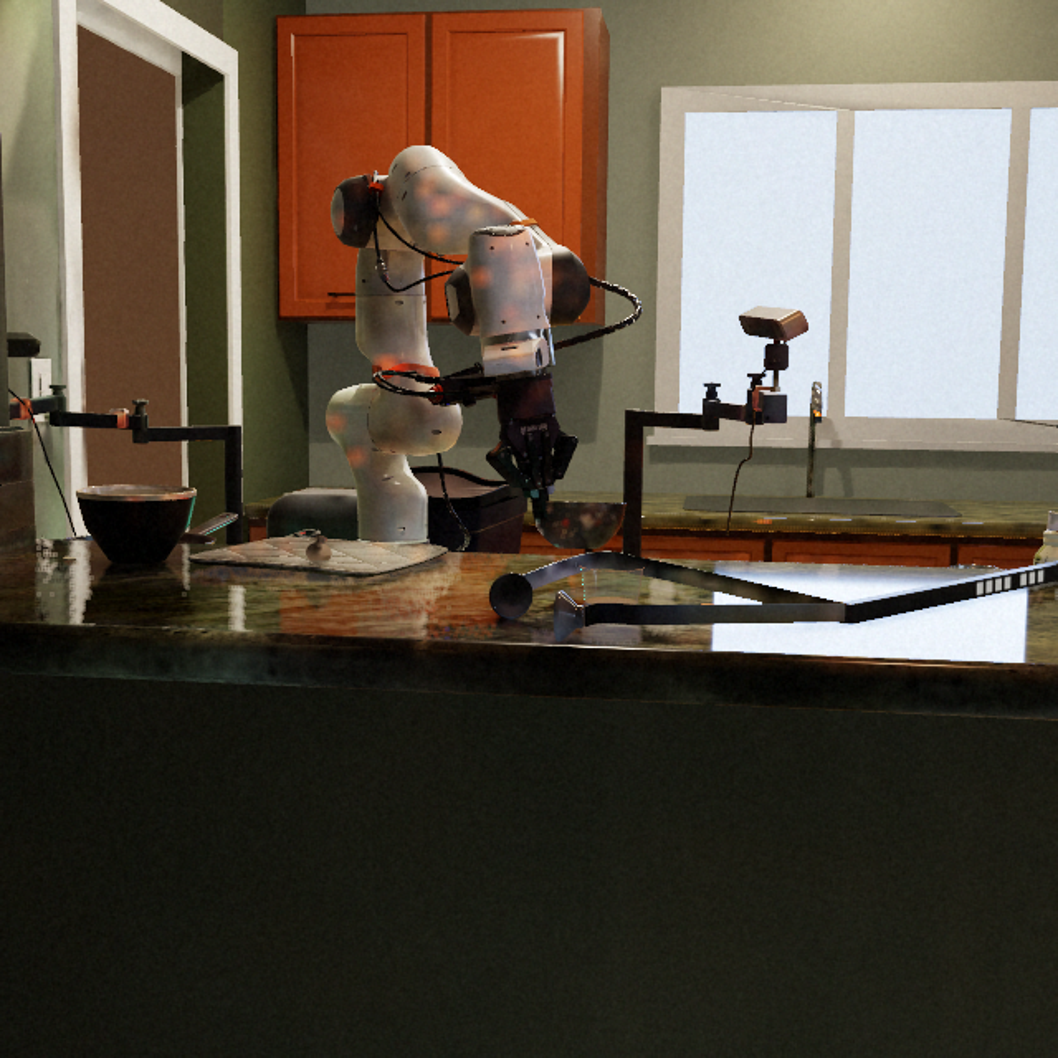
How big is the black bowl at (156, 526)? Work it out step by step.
Physical size ≈ 9.7 cm
Edge pixels: (84, 524), (190, 524)
Size in the image = 190 - 84 = 106 px
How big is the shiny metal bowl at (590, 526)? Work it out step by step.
Physical size ≈ 10.7 cm
Edge pixels: (535, 524), (621, 524)
Size in the image = 621 - 535 = 86 px
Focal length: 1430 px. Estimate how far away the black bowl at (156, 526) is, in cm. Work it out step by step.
Depth = focal length · physical size / size in the image = 1430 · 9.7 / 106 = 130.9 cm
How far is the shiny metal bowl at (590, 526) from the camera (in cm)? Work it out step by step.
Depth = focal length · physical size / size in the image = 1430 · 10.7 / 86 = 177.9 cm
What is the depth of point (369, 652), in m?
1.015
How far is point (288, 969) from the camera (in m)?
1.367
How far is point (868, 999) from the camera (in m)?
1.293
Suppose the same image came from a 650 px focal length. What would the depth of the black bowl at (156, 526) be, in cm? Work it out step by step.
Depth = focal length · physical size / size in the image = 650 · 9.7 / 106 = 59.5 cm
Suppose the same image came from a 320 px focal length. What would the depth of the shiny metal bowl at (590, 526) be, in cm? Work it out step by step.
Depth = focal length · physical size / size in the image = 320 · 10.7 / 86 = 39.8 cm
